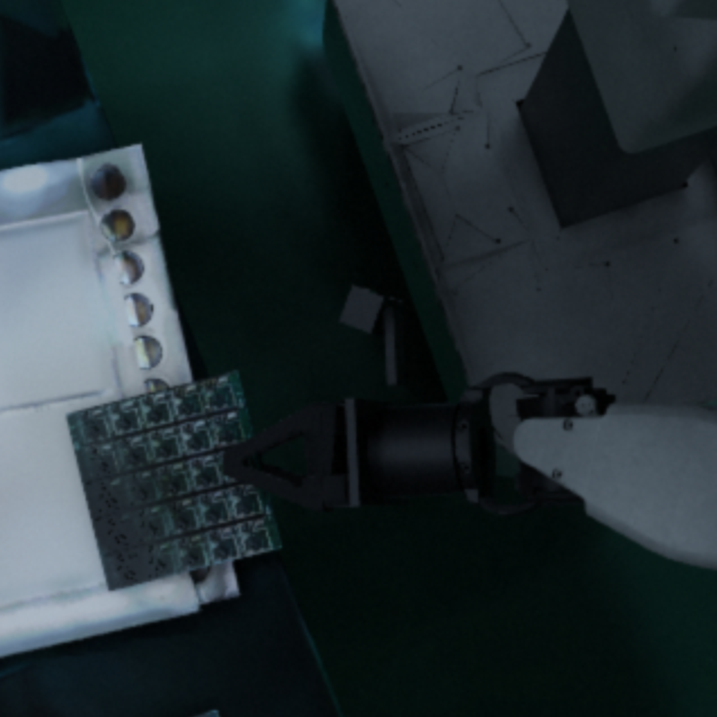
what depth is the spot at column 339, row 485 at
I need it in m.
Answer: 1.49 m
Which one is farther, camera-wise: the spot at column 158, row 152 or the spot at column 567, row 183?
Answer: The spot at column 158, row 152
From the camera, how far is the spot at column 219, row 32? I need it in m.
Answer: 2.42 m
how far away is the spot at column 343, row 163 from the camera in this shot
I need it in m.
Answer: 2.41 m
Which one is closer up, the spot at column 594, row 16 or the spot at column 231, row 287?
Answer: The spot at column 594, row 16
How far from the spot at column 343, row 163 is the spot at column 231, row 287? I need it in m.
Answer: 0.17 m
dist the spot at column 594, row 16 to the spot at column 219, row 32? I need it in m.
Answer: 0.80 m
